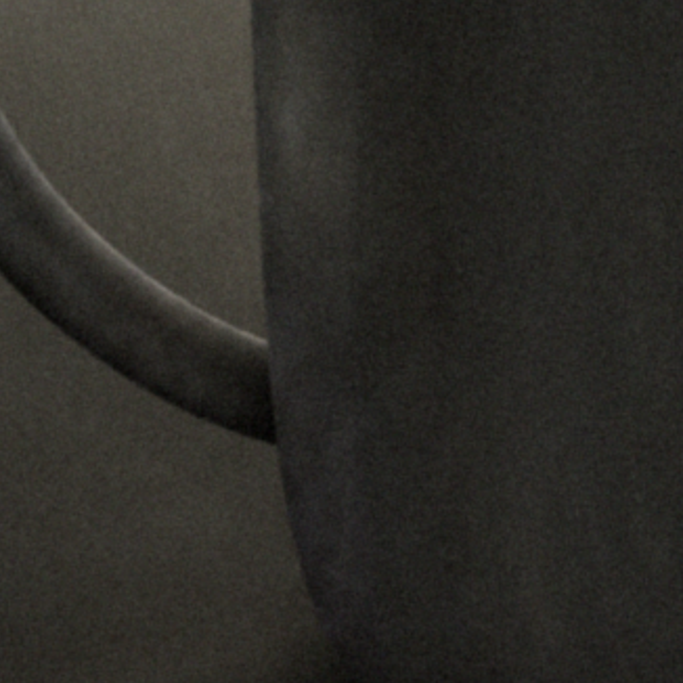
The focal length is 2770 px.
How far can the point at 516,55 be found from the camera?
23.5 cm

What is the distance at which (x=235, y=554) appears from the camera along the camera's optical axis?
1.058 feet

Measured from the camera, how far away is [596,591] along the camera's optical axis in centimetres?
25.3

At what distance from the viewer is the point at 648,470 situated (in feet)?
0.81

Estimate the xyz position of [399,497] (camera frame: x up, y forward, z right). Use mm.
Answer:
(-15, 260, 5)

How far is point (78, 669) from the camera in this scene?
0.972 feet

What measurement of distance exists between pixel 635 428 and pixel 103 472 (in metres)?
0.11

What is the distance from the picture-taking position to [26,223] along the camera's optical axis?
0.28 meters

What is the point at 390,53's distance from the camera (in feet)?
0.80

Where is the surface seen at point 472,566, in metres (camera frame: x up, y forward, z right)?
(-0.021, 0.257, 0.012)

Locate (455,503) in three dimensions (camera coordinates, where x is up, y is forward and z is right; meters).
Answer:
(-0.015, 0.255, 0.010)

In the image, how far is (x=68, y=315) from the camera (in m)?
0.28

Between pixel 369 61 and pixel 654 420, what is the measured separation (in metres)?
0.04

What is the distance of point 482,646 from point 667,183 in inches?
2.02

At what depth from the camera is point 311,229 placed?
25.9cm
